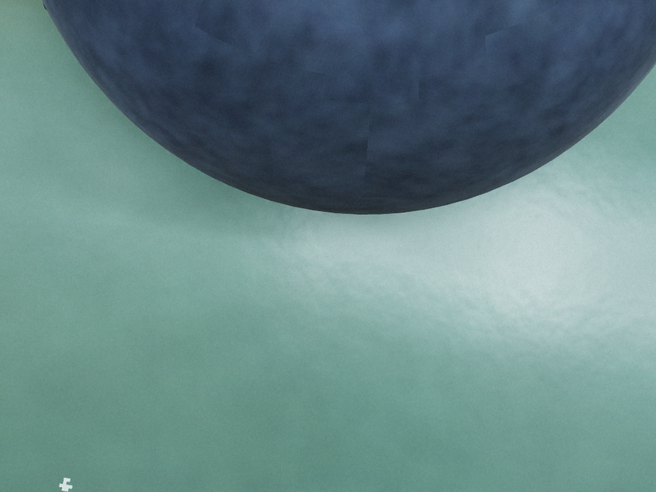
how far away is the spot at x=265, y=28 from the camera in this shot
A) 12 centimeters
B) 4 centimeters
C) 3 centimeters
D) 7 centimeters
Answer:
A) 12 centimeters
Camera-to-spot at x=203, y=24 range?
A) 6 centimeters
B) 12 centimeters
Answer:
B) 12 centimeters
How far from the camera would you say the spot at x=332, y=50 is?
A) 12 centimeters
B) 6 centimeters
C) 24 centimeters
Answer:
A) 12 centimeters
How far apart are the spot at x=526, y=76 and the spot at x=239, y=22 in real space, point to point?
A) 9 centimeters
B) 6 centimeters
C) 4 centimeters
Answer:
C) 4 centimeters
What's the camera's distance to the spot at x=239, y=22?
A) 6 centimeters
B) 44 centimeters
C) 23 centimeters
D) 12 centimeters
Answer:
D) 12 centimeters
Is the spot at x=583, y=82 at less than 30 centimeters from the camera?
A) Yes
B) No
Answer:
A) Yes
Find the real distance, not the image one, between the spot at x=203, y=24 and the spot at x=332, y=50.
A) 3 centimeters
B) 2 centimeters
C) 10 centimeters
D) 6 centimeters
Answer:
B) 2 centimeters
